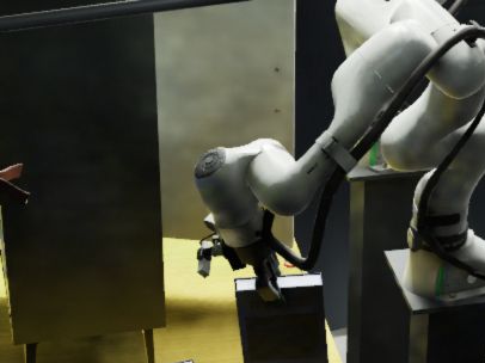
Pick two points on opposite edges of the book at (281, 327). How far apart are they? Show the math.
Actual span ~ 16.7 cm
Edge pixels: (240, 331), (325, 324)
Span in the image = sqrt((325 - 240)**2 + (331 - 324)**2) = 85 px
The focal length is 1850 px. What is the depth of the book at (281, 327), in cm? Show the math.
Distance = focal length * actual span / span in the image = 1850 * 16.7 / 85 = 363.5 cm
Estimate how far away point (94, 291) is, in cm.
377.0
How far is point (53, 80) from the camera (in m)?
3.503
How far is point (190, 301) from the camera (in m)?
4.160
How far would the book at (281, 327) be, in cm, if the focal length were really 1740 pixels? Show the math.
Distance = focal length * actual span / span in the image = 1740 * 16.7 / 85 = 341.9 cm
